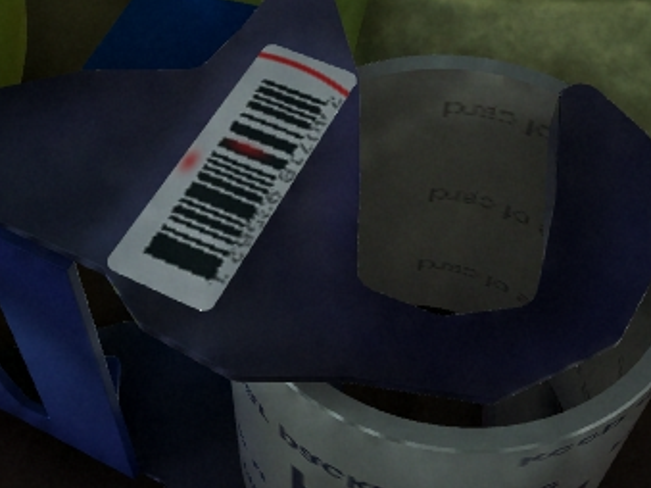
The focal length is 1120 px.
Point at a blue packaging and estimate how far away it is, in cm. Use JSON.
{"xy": [525, 196], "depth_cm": 14.3}
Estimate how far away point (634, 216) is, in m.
0.12
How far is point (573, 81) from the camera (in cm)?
15.8
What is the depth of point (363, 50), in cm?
16.8
